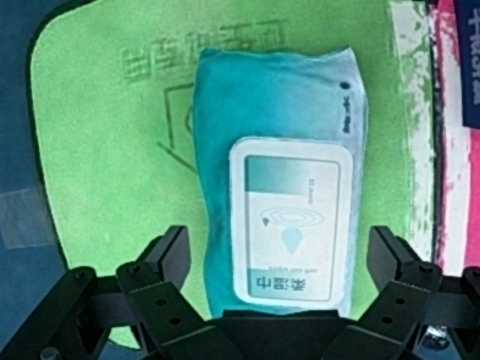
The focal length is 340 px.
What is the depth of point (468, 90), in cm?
19.3
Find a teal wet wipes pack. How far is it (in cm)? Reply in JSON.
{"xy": [312, 117], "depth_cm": 17.2}
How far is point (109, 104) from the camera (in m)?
0.20
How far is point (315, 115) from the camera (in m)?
0.17
